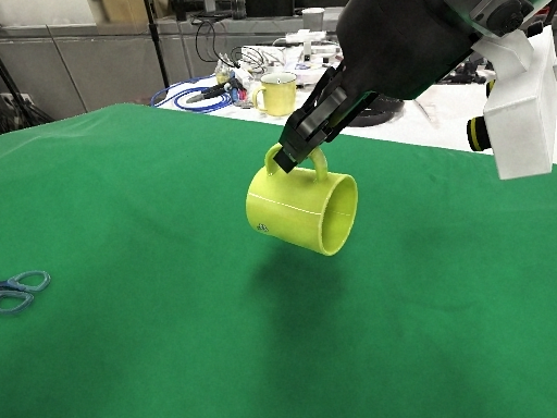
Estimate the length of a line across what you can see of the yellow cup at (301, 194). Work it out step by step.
True span: about 12.2 cm
Edge pixels: (253, 177), (355, 213)
Span in pixels = sqrt((355 - 253)^2 + (213 - 177)^2) = 108 px
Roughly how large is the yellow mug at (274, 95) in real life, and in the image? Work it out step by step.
True span: about 12.4 cm
Edge pixels: (274, 71), (274, 116)
Span in pixels = 116 - 71 = 45 px
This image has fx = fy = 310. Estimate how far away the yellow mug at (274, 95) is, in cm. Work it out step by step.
Depth = focal length * true span / span in pixels = 310 * 12.4 / 45 = 85.4 cm
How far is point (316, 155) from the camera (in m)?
0.287
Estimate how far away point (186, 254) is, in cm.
42.9
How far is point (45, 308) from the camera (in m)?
0.379
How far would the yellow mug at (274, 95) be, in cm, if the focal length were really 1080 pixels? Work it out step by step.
Depth = focal length * true span / span in pixels = 1080 * 12.4 / 45 = 297.6 cm
